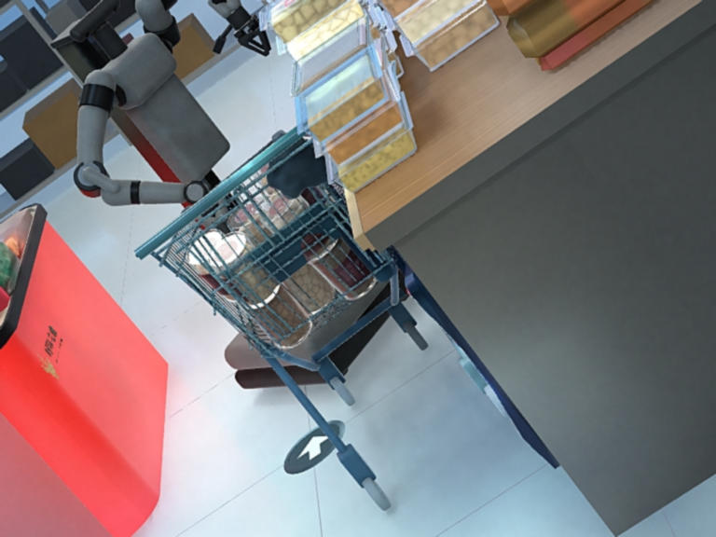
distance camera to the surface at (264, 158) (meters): 3.82
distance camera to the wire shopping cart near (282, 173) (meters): 3.93
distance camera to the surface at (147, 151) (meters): 4.97
